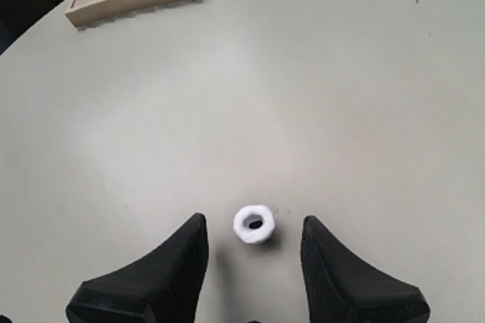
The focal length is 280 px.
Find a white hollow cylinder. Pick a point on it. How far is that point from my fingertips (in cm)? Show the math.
Where the fingertips would meet: at (254, 232), depth ≈ 12.5 cm
White hollow cylinder: at (263, 211), depth ≈ 12.1 cm
Forward = object depth - fingertip depth = 12.1 - 12.5 = -0.4 cm
Right of the fingertips ≈ 0.4 cm
Down from the fingertips ≈ -1.0 cm
Distance = sqrt(forward^2 + right^2 + down^2) = sqrt((-0.4)^2 + 0.4^2 + (-1.0)^2) = 1.1 cm
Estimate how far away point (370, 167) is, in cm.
14.8
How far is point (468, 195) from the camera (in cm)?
14.2
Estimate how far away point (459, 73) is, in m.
0.16
